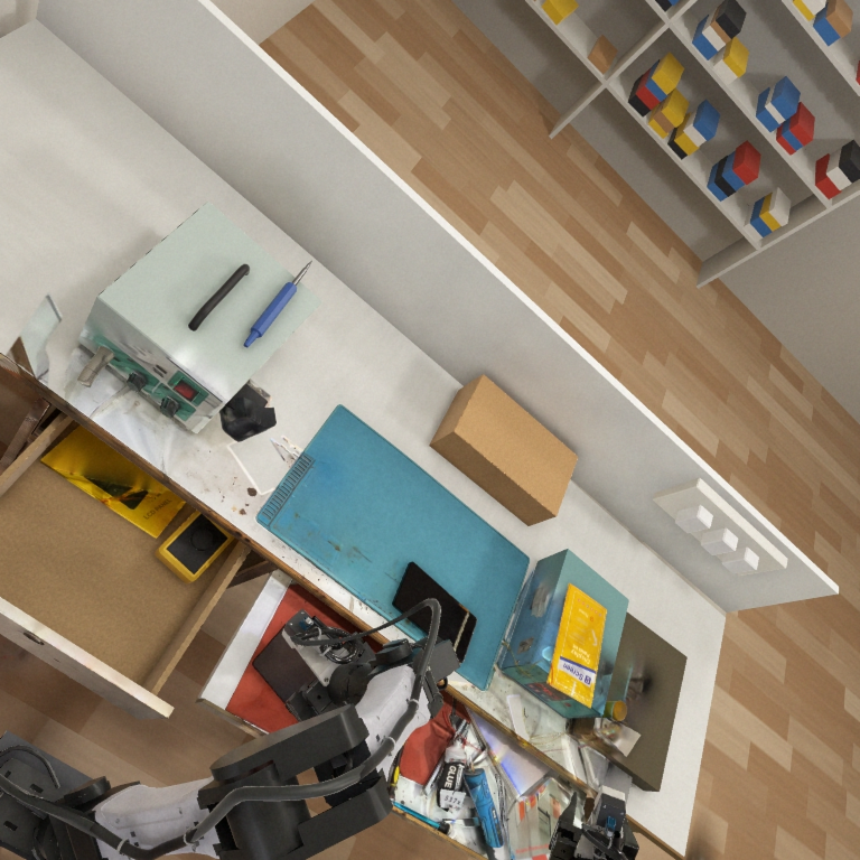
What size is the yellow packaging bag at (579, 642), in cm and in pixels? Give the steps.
Real size ≈ 16.6 cm
Edge pixels: (568, 695), (590, 598)
Size in the image = √((590 − 568)² + (695 − 598)²) = 99 px
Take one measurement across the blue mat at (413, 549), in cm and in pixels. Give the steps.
Real size ≈ 44.3 cm
Edge pixels: (295, 460), (508, 622)
Size in the image = √((508 − 295)² + (622 − 460)²) = 268 px
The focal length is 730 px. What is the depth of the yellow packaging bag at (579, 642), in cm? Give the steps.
Depth = focal length × real size / size in the image = 730 × 16.6 / 99 = 122.4 cm
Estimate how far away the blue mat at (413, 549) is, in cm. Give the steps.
Depth = focal length × real size / size in the image = 730 × 44.3 / 268 = 120.7 cm
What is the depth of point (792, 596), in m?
1.41
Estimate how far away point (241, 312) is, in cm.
97.2
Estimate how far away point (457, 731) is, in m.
1.14
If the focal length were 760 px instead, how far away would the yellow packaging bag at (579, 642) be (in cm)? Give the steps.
Depth = focal length × real size / size in the image = 760 × 16.6 / 99 = 127.4 cm
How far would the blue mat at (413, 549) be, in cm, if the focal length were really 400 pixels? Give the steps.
Depth = focal length × real size / size in the image = 400 × 44.3 / 268 = 66.1 cm
